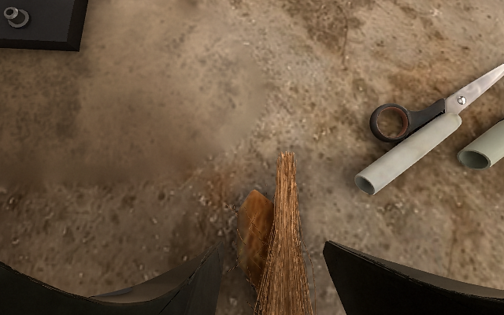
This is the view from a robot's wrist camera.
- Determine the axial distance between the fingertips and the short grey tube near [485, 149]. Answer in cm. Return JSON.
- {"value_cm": 3.9}
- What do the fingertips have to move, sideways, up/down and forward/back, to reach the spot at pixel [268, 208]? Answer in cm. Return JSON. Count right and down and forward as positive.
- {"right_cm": -0.2, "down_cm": -0.9, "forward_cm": 1.6}
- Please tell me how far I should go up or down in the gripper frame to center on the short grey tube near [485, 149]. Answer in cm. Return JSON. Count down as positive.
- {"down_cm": -4.1}
